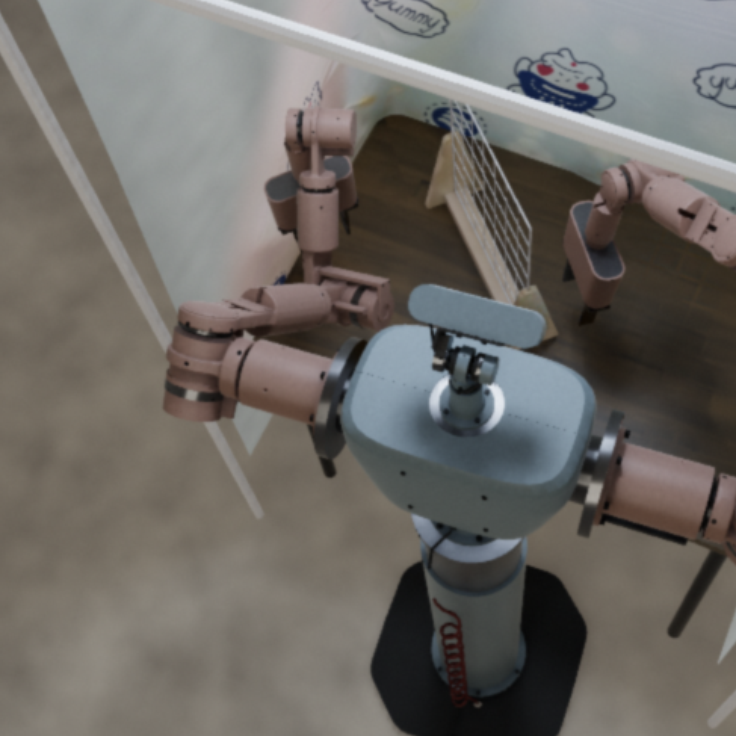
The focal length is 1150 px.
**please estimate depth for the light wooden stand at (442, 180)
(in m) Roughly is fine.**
2.2 metres

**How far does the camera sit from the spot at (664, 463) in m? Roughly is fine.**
1.4 metres

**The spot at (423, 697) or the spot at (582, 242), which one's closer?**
the spot at (582, 242)

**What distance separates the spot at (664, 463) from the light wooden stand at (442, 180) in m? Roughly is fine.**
1.0 metres

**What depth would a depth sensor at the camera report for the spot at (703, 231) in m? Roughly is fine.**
1.5 metres

